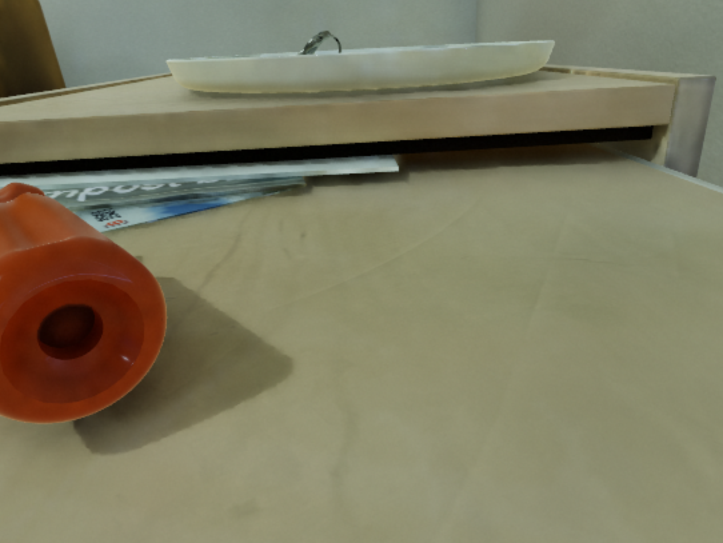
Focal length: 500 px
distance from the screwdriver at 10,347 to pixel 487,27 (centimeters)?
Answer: 89.2
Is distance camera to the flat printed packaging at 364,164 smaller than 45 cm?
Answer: yes
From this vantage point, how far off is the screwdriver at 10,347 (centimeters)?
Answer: 6.9
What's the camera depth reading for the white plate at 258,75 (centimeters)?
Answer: 24.5
